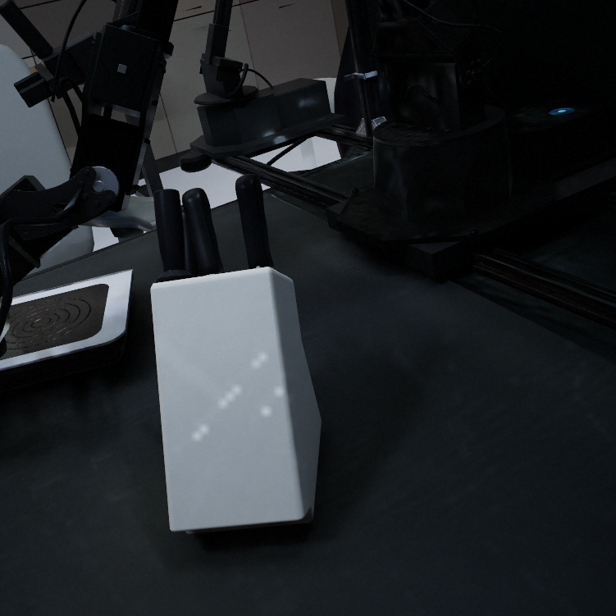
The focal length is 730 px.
As the crow flies, the sharpening steel seen at x=174, y=230 to the kitchen knife seen at x=207, y=242 is 0.021 meters.
The vector from the spot at x=335, y=124 to the white holder seen at x=231, y=399 has a length of 0.821 meters.
The white holder seen at x=231, y=399 has a depth from the camera of 0.391 meters.
